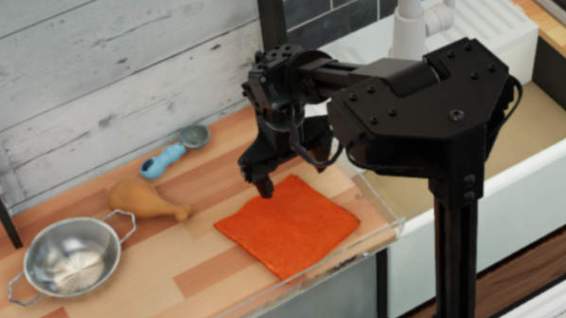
depth of the chicken drumstick at (148,205): 103.0 cm
the scoop at (189,139) z distance from camera: 111.2 cm
the silver metal bowl at (72,250) range from camera: 102.6 cm
the tap lever at (446,15) camera range: 114.1 cm
distance from the silver metal bowl at (72,250) to the scoop at (189,139): 18.5 cm
camera-to-orange cloth at (318,227) distance: 101.3 cm
estimated depth of pixel (469,278): 64.0 cm
depth of pixel (13,248): 103.7 cm
